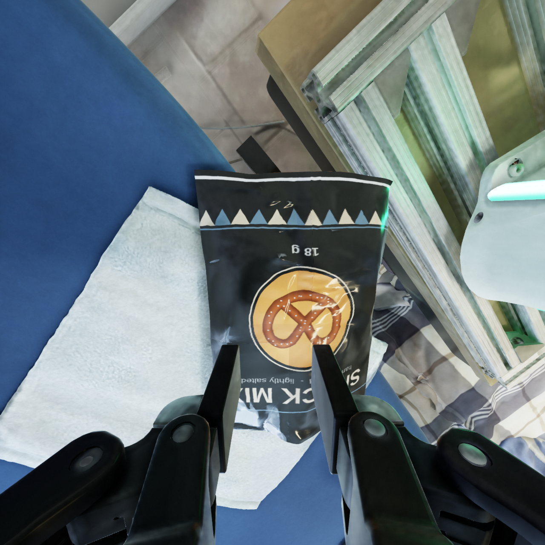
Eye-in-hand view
(1) what is distance of point column 412, row 296 to the camera
No need to be exact. Say it as you would aloud.
Solution: forty-two centimetres
(2) what is distance of point column 362, row 206 to the camera
No need to be exact. Say it as you would aloud.
Solution: fifteen centimetres
(3) what is distance of point column 282, row 474 to the camera
No need to be exact. Say it as you would aloud.
Solution: twenty-three centimetres
(4) what is distance of point column 104, row 38 to the camera
No need to be exact. Say it as you would aloud.
Solution: twelve centimetres
(5) what is distance of point column 281, row 463 to the camera
No need to be exact. Say it as you would aloud.
Solution: twenty-three centimetres
